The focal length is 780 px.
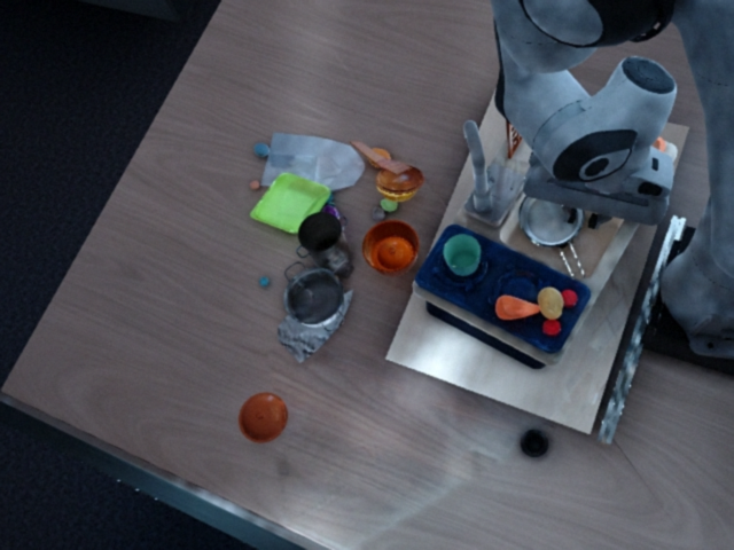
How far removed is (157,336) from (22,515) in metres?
1.022

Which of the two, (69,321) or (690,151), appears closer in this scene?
(690,151)

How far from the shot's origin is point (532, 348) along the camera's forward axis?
3.626ft

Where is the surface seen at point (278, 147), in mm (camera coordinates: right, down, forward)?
(-165, -237, 1453)

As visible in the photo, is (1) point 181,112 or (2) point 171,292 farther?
(1) point 181,112

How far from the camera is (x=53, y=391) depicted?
1.340m

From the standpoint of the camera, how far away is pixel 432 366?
1.229m

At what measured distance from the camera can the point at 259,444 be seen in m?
1.235

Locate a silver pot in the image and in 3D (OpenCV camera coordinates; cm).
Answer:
(320, 306), at (-7.7, 5.2, 130.6)

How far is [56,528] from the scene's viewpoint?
200.9 centimetres

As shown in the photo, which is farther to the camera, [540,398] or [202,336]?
[202,336]

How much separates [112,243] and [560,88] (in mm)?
866

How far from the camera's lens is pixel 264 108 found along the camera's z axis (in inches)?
59.01

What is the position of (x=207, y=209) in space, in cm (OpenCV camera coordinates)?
(-29.2, -12.0, 143.1)

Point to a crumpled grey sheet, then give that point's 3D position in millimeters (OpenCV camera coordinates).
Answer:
[301,334], at (-109, 97, 1293)

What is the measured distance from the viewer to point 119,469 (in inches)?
33.74

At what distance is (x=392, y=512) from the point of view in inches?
45.48

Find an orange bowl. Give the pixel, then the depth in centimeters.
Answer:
[372, 237], 131.4 centimeters

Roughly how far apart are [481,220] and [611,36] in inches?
24.27

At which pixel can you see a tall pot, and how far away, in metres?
[333,252], 1.267 metres

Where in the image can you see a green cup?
(468, 252)

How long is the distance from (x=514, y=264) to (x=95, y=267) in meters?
0.761
